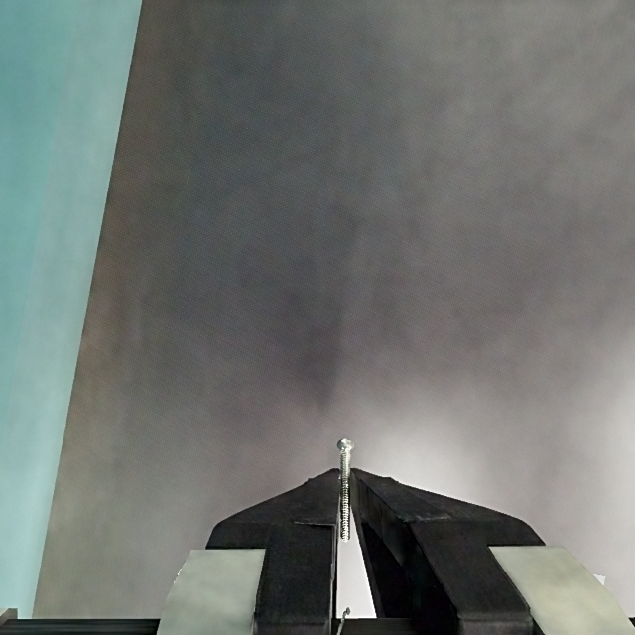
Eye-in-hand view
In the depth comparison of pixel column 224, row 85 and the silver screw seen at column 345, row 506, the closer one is the silver screw seen at column 345, row 506.
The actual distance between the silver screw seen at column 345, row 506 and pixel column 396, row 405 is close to 2.2 inches.
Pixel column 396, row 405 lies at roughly 6.4 inches from the camera.
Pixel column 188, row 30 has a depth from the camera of 6.0 inches.
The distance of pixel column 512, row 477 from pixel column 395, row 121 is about 7.6 inches.
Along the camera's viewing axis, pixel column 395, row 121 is 6.1 inches out.
